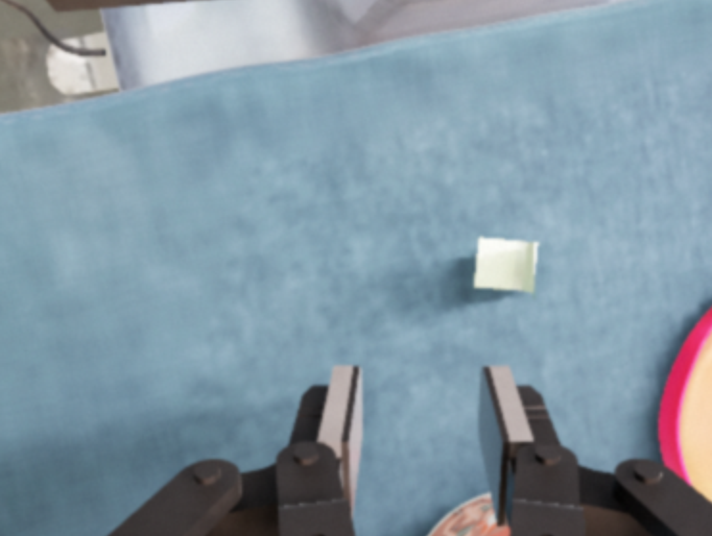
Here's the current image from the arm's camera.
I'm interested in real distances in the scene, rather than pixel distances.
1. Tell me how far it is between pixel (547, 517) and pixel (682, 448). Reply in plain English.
Best guess: 8.1 inches.
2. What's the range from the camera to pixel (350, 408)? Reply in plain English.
Close to 6.5 inches.
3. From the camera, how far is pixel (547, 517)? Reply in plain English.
4.7 inches, roughly.
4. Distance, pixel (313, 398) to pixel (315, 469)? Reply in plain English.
Around 1.4 inches, point to point.
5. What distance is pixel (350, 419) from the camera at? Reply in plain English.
Estimated at 6.3 inches.
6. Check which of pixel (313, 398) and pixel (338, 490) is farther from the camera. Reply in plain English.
Pixel (313, 398) is deeper.
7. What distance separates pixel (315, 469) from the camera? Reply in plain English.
5.6 inches, roughly.
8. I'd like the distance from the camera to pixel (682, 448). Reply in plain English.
Looks like 11.6 inches.
